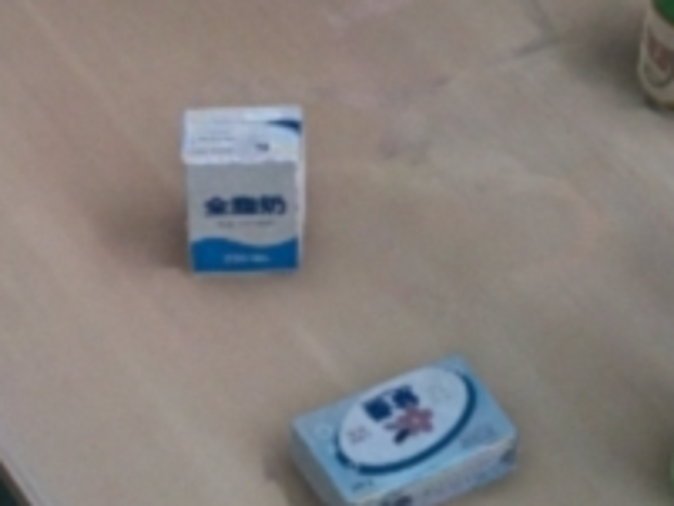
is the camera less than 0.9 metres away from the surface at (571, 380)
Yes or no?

no

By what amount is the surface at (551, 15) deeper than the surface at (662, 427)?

approx. 0.19 metres

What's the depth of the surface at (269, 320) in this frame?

approx. 1.24 metres

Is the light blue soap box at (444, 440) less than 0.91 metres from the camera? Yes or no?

no

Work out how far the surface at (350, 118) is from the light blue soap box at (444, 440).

approx. 0.26 metres

